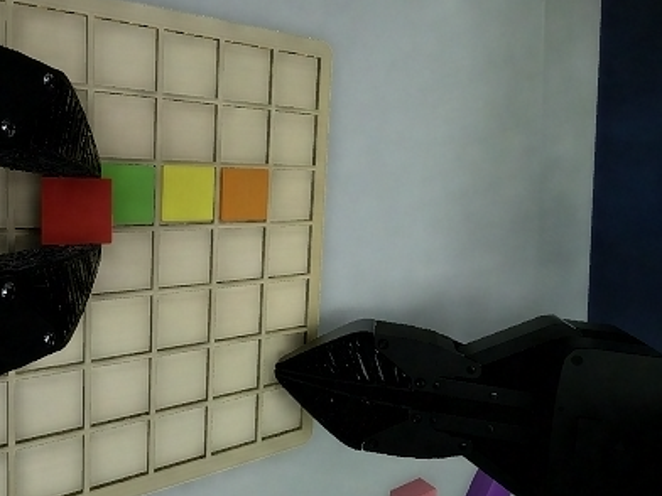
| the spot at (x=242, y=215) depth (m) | 0.248 |
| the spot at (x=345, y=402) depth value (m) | 0.268 |
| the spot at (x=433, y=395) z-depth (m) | 0.280 |
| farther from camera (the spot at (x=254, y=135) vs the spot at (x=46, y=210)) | spot at (x=254, y=135) |
